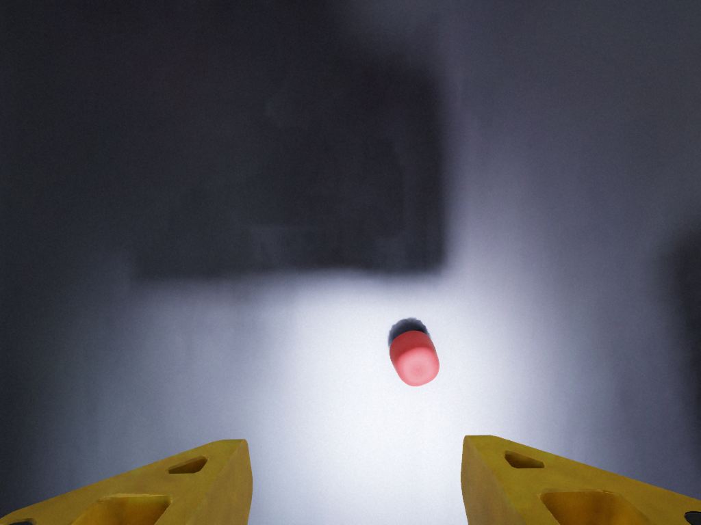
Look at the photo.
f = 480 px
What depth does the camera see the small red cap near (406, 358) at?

15.3 cm

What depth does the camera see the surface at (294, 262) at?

16.2 cm

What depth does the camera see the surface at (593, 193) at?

16.0 cm

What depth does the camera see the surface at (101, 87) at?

15.3 cm

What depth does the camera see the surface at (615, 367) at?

16.9 cm

